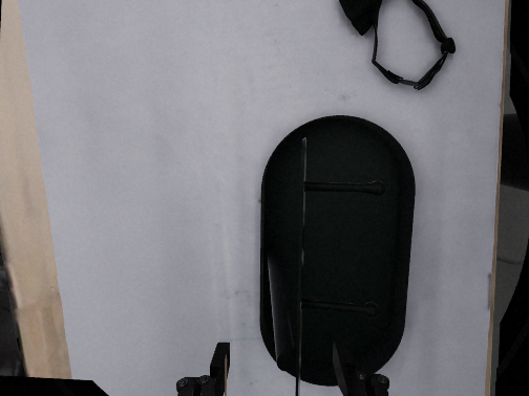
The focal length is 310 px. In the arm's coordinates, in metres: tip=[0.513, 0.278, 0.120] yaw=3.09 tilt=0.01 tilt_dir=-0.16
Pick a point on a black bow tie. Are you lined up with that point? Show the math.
Black bow tie: pixel (366, 7)
Where the gripper would land: (280, 269)
Error right in the picture: about 0.085 m
Error up in the picture: about 0.252 m
Picture right, in the arm's axes = (cos(yaw), sin(yaw)) = (cos(3.09), sin(3.09)) = (-0.999, 0.052)
Picture up, in the arm's axes = (-sin(yaw), cos(yaw)) = (-0.052, -0.999)
Move = error right * picture right + error up * picture up = 0.085 * (-0.999, 0.052) + 0.252 * (-0.052, -0.999) = (-0.098, -0.247) m
New position = tip + move = (0.513, 0.278) + (-0.098, -0.247) = (0.415, 0.031) m
Length of the move = sqrt((-0.098)^2 + (-0.247)^2) = 0.266 m
Lined up (within 0.02 m)? 0.266 >= 0.02, so no
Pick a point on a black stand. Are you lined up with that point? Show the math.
Black stand: pixel (320, 281)
Where the gripper would land: (280, 269)
Error right in the picture: about 0.047 m
Error up in the picture: about -0.044 m
Picture right, in the arm's axes = (cos(yaw), sin(yaw)) = (cos(3.09), sin(3.09)) = (-0.999, 0.052)
Picture up, in the arm's axes = (-sin(yaw), cos(yaw)) = (-0.052, -0.999)
Move = error right * picture right + error up * picture up = 0.047 * (-0.999, 0.052) + (-0.044) * (-0.052, -0.999) = (-0.045, 0.046) m
New position = tip + move = (0.513, 0.278) + (-0.045, 0.046) = (0.468, 0.324) m
Length of the move = sqrt((-0.045)^2 + 0.046^2) = 0.064 m
Lined up (within 0.02 m)? 0.064 >= 0.02, so no
